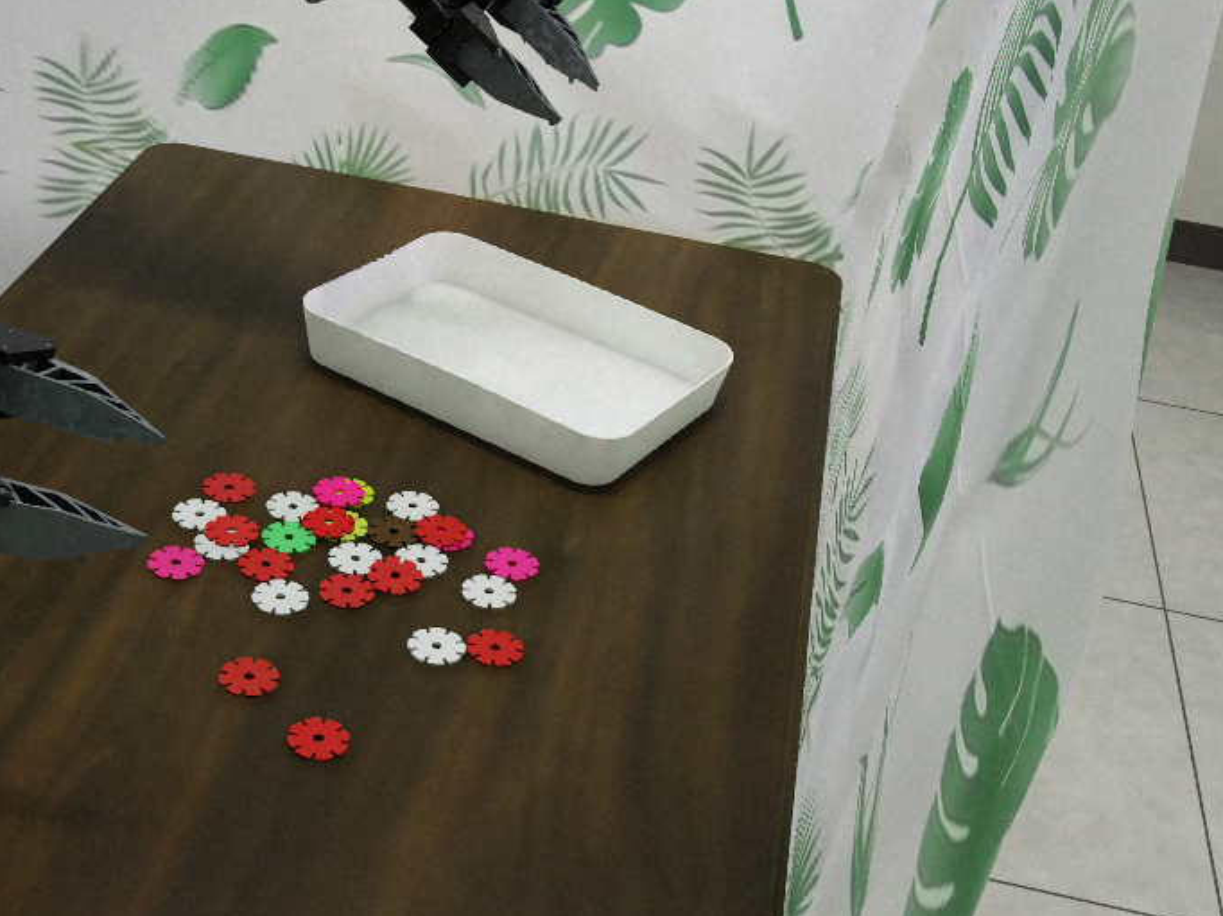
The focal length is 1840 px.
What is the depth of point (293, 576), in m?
1.069
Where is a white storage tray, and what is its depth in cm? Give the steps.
Location: (456, 323)
Edges: (337, 278), (684, 426)
Span in pixels = √((684 - 337)² + (426 - 278)²) = 377 px
Physical span ≈ 27.4 cm
Depth = focal length · physical span / span in pixels = 1840 · 27.4 / 377 = 133.7 cm
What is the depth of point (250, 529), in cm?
109.5
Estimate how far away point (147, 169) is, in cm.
152.1
